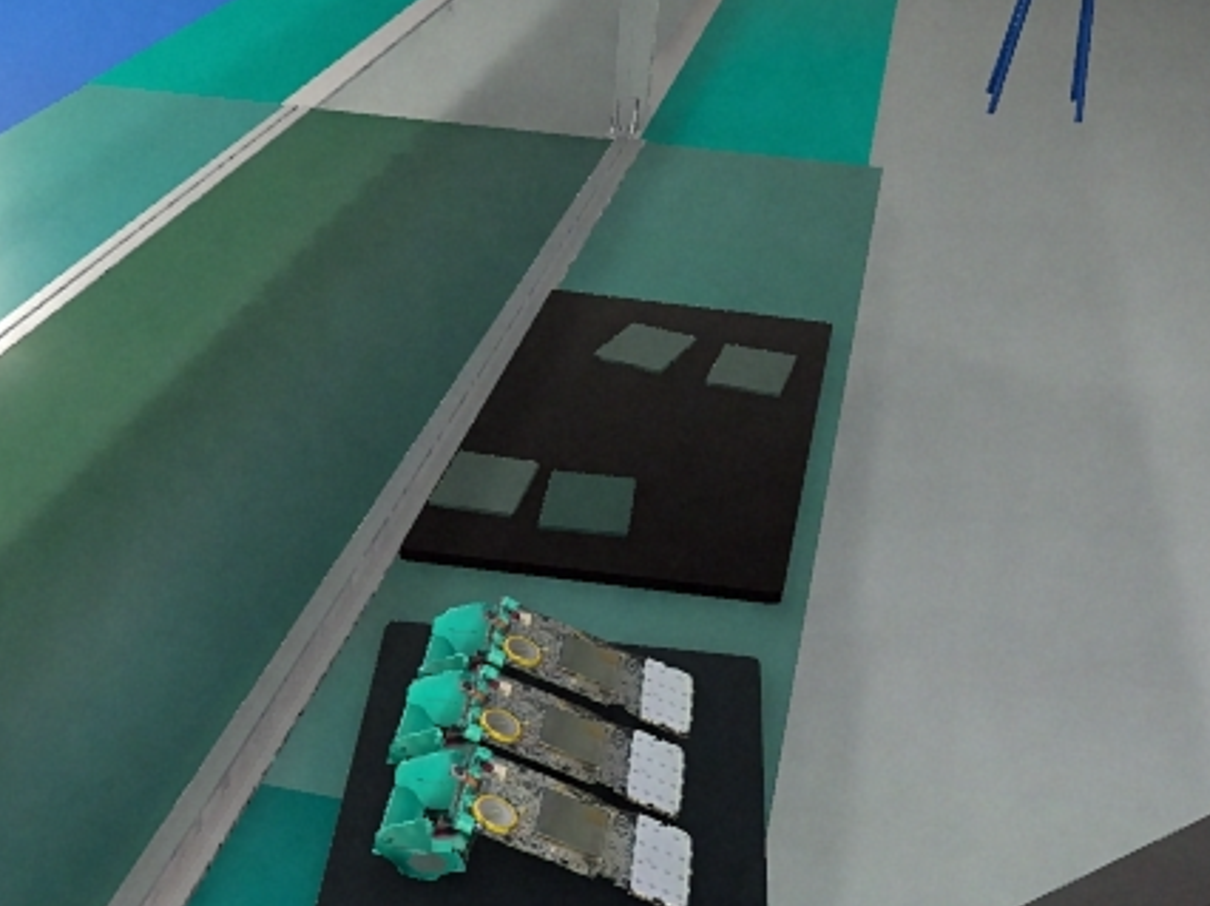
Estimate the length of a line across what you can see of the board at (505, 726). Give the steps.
True size ≈ 17.4 cm
Endpoints: (406, 708), (683, 760)
Apparent size = √((683 − 406)² + (760 − 708)²) = 282 px
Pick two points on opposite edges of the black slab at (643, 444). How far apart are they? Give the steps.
True size ≈ 28.3 cm
Endpoints: (471, 423), (806, 464)
Apparent size = √((806 − 471)² + (464 − 423)²) = 337 px
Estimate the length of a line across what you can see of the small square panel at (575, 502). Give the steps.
True size ≈ 6.6 cm
Endpoints: (545, 499), (630, 508)
Apparent size = √((630 − 545)² + (508 − 499)²) = 85 px
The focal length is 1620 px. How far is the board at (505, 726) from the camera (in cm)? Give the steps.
Distance from the camera = focal length × true size / apparent size = 1620 × 17.4 / 282 = 100.0 cm
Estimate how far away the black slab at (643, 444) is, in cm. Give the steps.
Distance from the camera = focal length × true size / apparent size = 1620 × 28.3 / 337 = 136.0 cm
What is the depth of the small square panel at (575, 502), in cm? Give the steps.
Distance from the camera = focal length × true size / apparent size = 1620 × 6.6 / 85 = 125.8 cm
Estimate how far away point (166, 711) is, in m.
1.04
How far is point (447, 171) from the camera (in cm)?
198.5
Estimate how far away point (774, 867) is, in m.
2.00
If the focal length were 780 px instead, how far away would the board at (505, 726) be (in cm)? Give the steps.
Distance from the camera = focal length × true size / apparent size = 780 × 17.4 / 282 = 48.1 cm
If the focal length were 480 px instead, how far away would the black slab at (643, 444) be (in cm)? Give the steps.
Distance from the camera = focal length × true size / apparent size = 480 × 28.3 / 337 = 40.3 cm
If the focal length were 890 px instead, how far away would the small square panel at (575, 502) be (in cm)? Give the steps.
Distance from the camera = focal length × true size / apparent size = 890 × 6.6 / 85 = 69.1 cm
